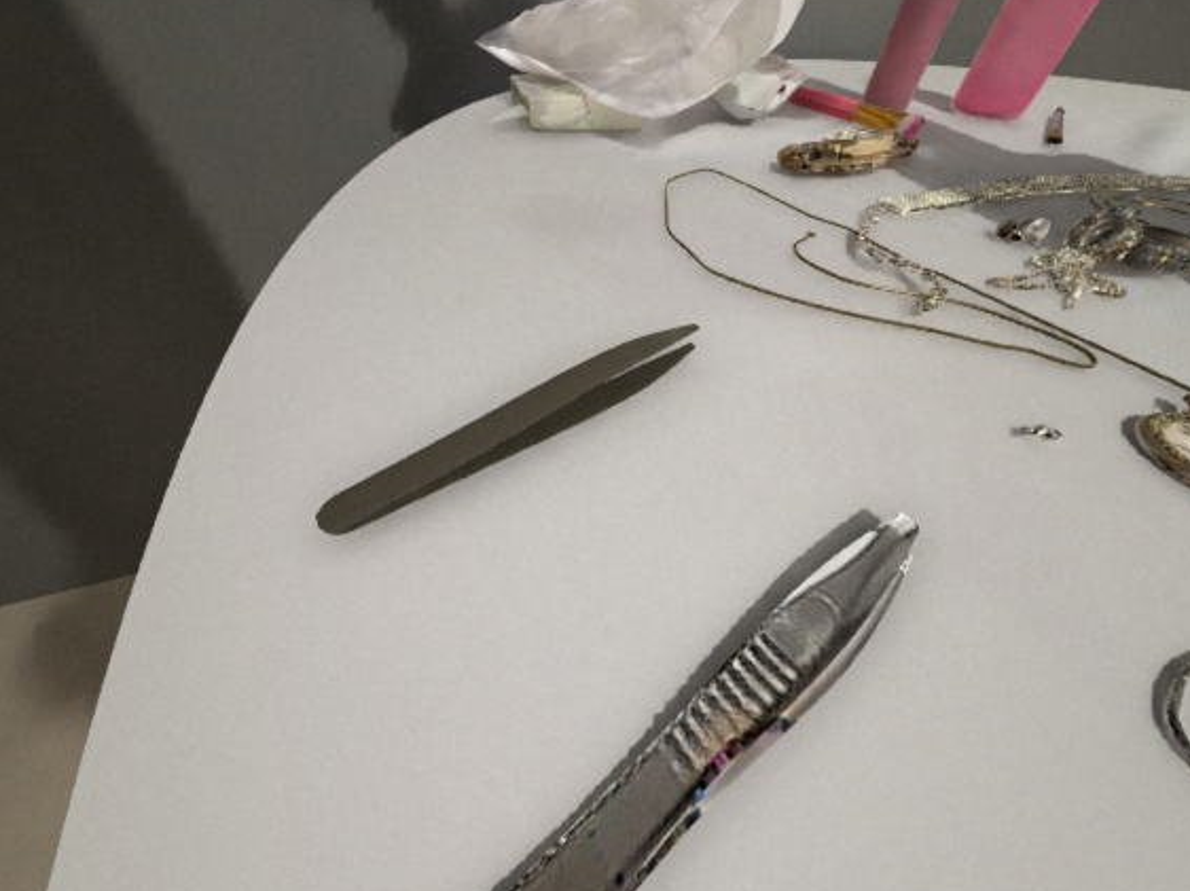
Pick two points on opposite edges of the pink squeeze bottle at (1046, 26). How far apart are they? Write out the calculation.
Physical size ≈ 5.3 cm
Endpoints: (1006, 1), (1071, 43)
Apparent size = √((1071 - 1006)² + (43 - 1)²) = 77 px
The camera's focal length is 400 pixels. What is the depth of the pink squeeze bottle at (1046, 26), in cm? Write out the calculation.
Distance from the camera = focal length × physical size / apparent size = 400 × 5.3 / 77 = 27.5 cm
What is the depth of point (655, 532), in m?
0.07
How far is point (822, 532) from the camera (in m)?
0.07
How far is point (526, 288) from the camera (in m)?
0.12
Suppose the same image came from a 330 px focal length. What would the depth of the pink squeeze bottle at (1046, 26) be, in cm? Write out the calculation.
Distance from the camera = focal length × physical size / apparent size = 330 × 5.3 / 77 = 22.7 cm
